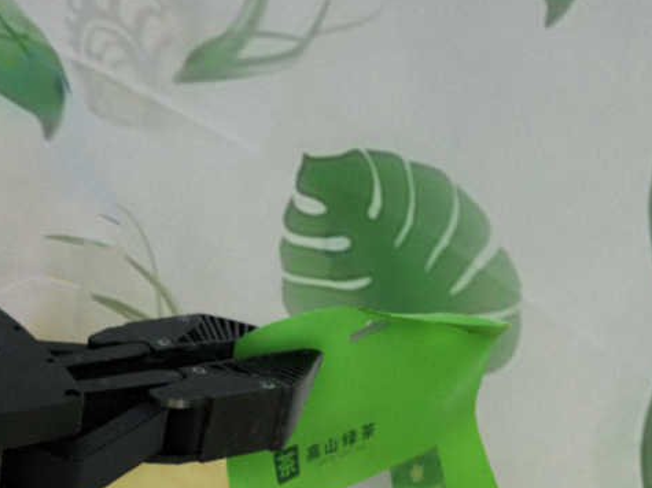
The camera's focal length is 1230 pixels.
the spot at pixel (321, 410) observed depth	51.4 centimeters
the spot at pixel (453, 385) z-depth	56.2 centimeters
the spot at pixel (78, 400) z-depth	38.3 centimeters
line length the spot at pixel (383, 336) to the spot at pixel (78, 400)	17.6 centimeters
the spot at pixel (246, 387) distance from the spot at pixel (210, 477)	32.7 centimeters
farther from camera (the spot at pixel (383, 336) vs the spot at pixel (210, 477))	the spot at pixel (210, 477)
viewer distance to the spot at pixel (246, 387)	44.3 centimeters
